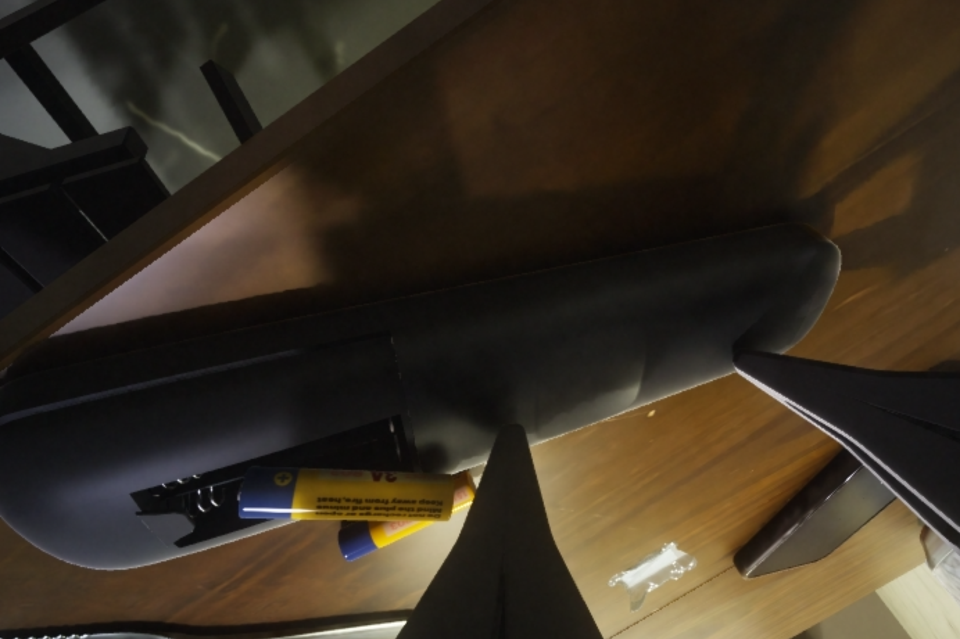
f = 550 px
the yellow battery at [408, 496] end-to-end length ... 1.7 inches
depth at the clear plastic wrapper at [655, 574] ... 11.9 inches
